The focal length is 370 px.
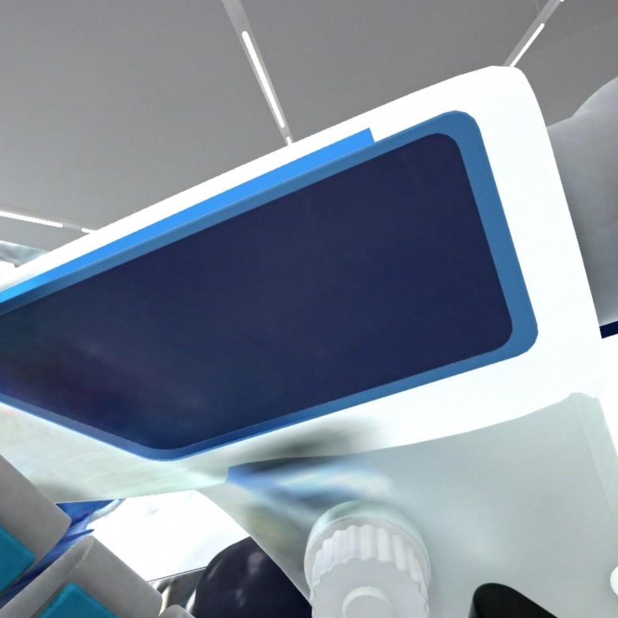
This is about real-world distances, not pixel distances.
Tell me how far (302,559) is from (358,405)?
2.25 inches

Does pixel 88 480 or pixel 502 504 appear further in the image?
pixel 88 480

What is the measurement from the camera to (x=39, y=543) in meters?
0.072

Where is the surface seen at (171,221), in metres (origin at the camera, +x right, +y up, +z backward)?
(-0.041, 0.026, -0.114)

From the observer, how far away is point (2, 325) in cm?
11.8

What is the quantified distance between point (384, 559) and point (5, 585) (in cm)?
8.3

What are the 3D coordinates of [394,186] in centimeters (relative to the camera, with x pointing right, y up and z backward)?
(2.2, 3.2, -10.2)

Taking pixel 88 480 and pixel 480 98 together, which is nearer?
pixel 480 98

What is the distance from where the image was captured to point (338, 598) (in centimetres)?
9.3

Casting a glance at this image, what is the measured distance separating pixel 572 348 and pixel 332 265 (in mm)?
70

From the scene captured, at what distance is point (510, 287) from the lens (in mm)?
101

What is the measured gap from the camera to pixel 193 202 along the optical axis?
11.4 cm

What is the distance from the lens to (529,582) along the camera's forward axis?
105 millimetres

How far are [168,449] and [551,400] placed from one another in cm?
11.6

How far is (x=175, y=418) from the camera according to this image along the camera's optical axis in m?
0.113

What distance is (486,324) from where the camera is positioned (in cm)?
10.1
